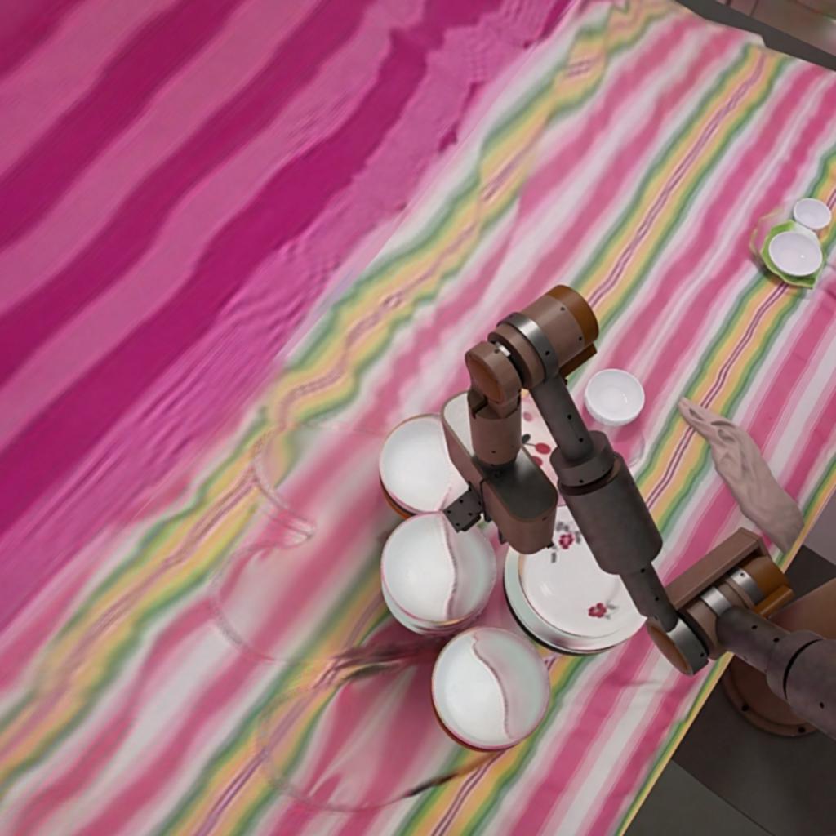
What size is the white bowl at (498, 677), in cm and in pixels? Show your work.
Physical span ≈ 12.9 cm
Opposite edges: (447, 643), (534, 730)
Span in pixels = sqrt((534 - 447)^2 + (730 - 643)^2) = 123 px
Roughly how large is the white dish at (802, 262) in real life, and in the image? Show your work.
Physical span ≈ 7.7 cm
Opposite edges: (769, 253), (822, 253)
Span in pixels = 822 - 769 = 53 px
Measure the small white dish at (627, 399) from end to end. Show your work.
Physical span ≈ 7.8 cm
Opposite edges: (586, 395), (644, 395)
Span in pixels = 644 - 586 = 58 px
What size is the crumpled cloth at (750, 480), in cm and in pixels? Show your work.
Physical span ≈ 21.5 cm
Opposite edges: (700, 405), (792, 543)
Span in pixels = sqrt((792 - 700)^2 + (543 - 405)^2) = 166 px
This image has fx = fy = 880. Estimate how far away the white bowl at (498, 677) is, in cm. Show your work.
Distance = focal length * physical span / span in pixels = 880 * 12.9 / 123 = 92.3 cm
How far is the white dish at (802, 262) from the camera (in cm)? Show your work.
Distance = focal length * physical span / span in pixels = 880 * 7.7 / 53 = 127.8 cm
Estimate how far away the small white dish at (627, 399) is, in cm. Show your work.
Distance = focal length * physical span / span in pixels = 880 * 7.8 / 58 = 118.3 cm
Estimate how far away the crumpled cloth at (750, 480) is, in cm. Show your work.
Distance = focal length * physical span / span in pixels = 880 * 21.5 / 166 = 114.0 cm
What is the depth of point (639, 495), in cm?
73.1
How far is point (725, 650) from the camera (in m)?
0.790
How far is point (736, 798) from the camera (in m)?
1.460
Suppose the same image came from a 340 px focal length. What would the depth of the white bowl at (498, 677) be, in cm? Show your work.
Distance = focal length * physical span / span in pixels = 340 * 12.9 / 123 = 35.7 cm
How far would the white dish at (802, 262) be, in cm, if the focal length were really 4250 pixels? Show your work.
Distance = focal length * physical span / span in pixels = 4250 * 7.7 / 53 = 617.5 cm
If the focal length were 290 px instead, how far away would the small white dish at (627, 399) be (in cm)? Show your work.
Distance = focal length * physical span / span in pixels = 290 * 7.8 / 58 = 39.0 cm
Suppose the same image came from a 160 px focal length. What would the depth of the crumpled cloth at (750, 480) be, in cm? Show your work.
Distance = focal length * physical span / span in pixels = 160 * 21.5 / 166 = 20.7 cm
